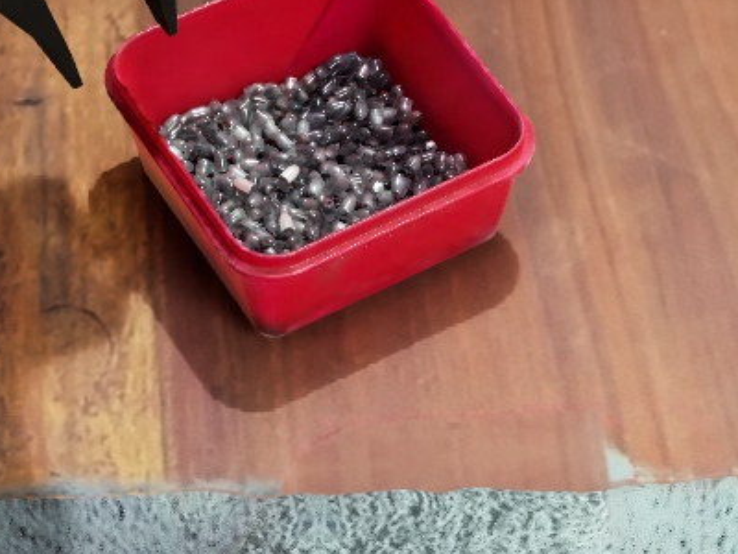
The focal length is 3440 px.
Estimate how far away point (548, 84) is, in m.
1.261
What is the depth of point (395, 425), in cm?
115.9
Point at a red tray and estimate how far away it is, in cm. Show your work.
Location: (499, 135)
Endpoints: (167, 204), (478, 59)
Size in the image = sqrt((478 - 167)^2 + (204 - 59)^2) = 343 px
Physical size ≈ 11.8 cm
Distance = focal length * physical size / size in the image = 3440 * 11.8 / 343 = 118.3 cm
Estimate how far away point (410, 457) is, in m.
1.151
